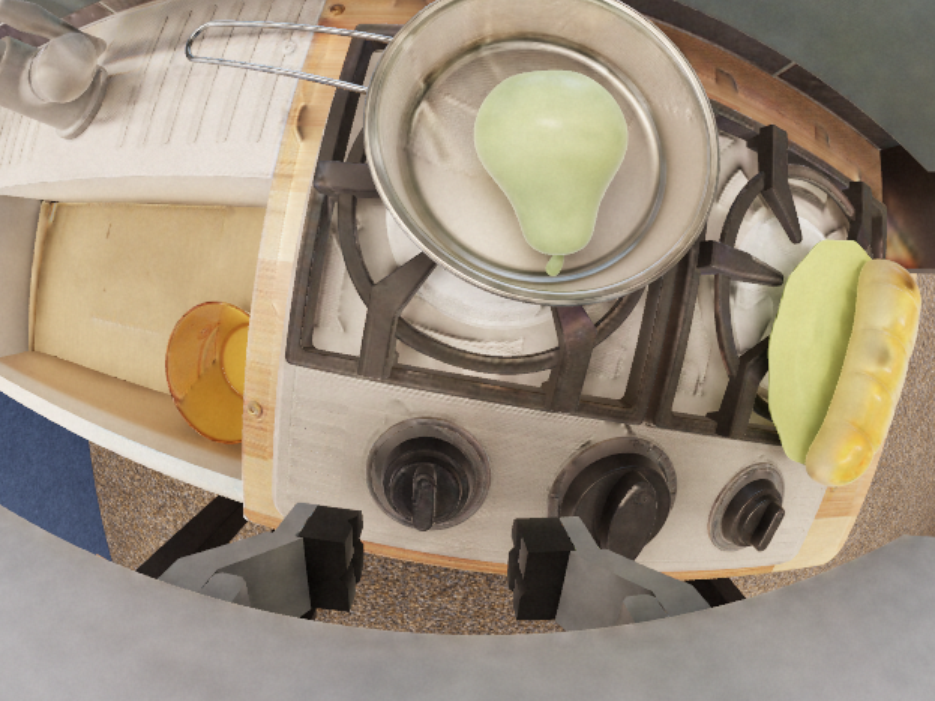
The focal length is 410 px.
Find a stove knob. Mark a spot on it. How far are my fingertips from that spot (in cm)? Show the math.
Where the fingertips would meet: pixel (436, 539), depth: about 8.9 cm
Stove knob: pixel (443, 481), depth: about 14.2 cm
Ahead = object depth - fingertip depth = 14.2 - 8.9 = 5.3 cm
Right of the fingertips: about 0.1 cm
Down from the fingertips: about 0.3 cm
Straight-line distance = sqrt(ahead^2 + right^2 + down^2) = sqrt(5.3^2 + 0.1^2 + 0.3^2) = 5.3 cm
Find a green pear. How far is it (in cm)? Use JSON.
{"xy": [545, 156], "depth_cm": 8.5}
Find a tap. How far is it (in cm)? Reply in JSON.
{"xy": [75, 71], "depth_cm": 10.2}
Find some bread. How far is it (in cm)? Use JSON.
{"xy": [857, 433], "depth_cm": 10.1}
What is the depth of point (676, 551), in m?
0.161
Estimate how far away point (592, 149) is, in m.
0.083
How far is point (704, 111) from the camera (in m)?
0.087
